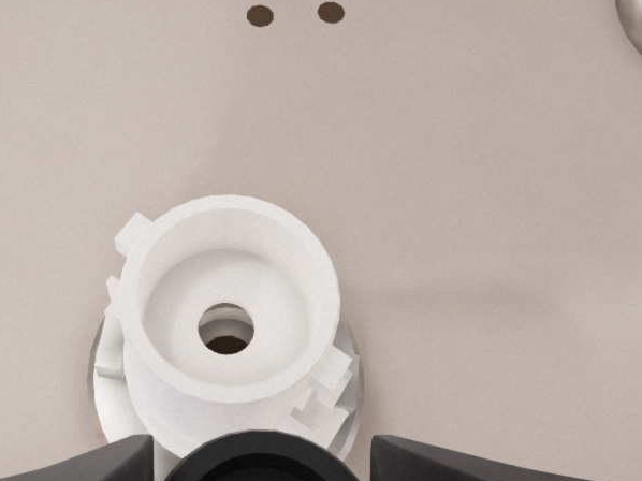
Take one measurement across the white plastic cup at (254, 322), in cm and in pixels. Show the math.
True span ~ 3.3 cm
Endpoints: (123, 331), (339, 317)
Span in the image = sqrt((339 - 123)**2 + (331 - 317)**2) = 216 px
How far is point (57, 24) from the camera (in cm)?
23.1
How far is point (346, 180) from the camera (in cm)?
20.7
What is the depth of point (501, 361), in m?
0.18
